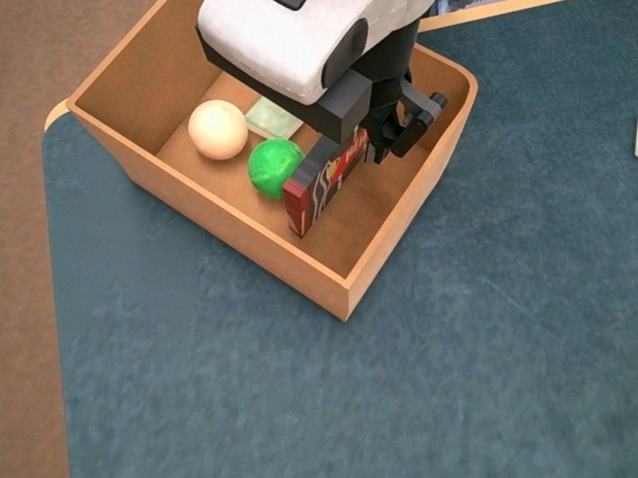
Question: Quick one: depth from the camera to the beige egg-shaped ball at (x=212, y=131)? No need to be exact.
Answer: 47 cm

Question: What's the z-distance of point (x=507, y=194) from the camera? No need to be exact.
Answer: 51 cm

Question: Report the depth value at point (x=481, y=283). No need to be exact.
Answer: 47 cm

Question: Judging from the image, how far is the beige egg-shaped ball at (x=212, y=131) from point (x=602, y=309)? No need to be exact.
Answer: 44 cm

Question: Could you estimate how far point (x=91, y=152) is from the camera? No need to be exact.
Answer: 54 cm

